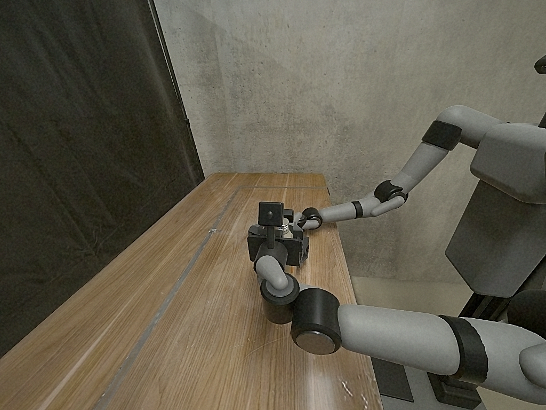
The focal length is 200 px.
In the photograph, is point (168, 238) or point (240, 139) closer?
point (168, 238)

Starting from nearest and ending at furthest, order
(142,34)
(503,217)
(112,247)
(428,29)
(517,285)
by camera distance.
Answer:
(503,217), (517,285), (112,247), (142,34), (428,29)

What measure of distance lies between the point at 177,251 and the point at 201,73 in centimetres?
97.3

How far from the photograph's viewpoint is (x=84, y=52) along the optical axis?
1.920 ft

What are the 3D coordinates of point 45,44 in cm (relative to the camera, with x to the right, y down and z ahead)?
(-55.2, -38.9, 49.0)

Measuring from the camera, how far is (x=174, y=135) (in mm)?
1017

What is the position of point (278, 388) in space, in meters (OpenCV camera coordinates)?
(0.009, 0.318, 0.351)

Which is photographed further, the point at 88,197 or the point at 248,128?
the point at 248,128

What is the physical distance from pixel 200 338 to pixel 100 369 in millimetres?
183

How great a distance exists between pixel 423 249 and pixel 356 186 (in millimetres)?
708

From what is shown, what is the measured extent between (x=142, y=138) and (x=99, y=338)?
2.218 feet

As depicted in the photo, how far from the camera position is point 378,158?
3.901 feet

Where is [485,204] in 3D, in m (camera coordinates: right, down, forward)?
(0.545, -0.001, 0.518)

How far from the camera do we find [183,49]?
106.2 cm

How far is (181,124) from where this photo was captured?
1096 millimetres

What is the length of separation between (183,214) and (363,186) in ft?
3.471

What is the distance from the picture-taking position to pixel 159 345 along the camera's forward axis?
42.0cm

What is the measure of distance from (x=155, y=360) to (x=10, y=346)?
0.323m

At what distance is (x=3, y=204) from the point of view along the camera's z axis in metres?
0.410

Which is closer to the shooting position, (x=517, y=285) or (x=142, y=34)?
(x=517, y=285)

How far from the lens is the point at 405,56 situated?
96.1 cm

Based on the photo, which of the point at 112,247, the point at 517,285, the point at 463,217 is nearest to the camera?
the point at 517,285

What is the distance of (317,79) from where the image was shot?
104.8 centimetres
